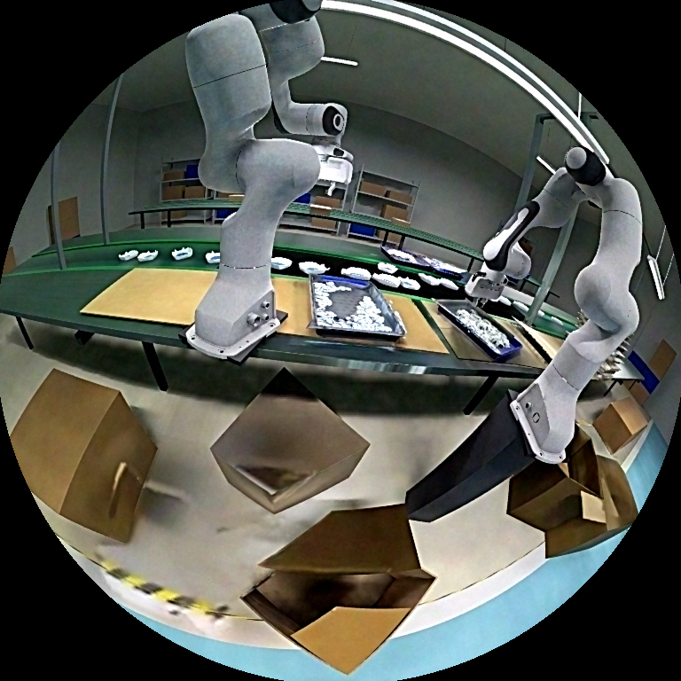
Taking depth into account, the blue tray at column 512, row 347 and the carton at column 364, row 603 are 112.7 centimeters apart.
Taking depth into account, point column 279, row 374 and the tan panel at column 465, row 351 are 70.3 centimeters apart.
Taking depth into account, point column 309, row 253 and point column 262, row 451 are 90.0 centimeters apart.
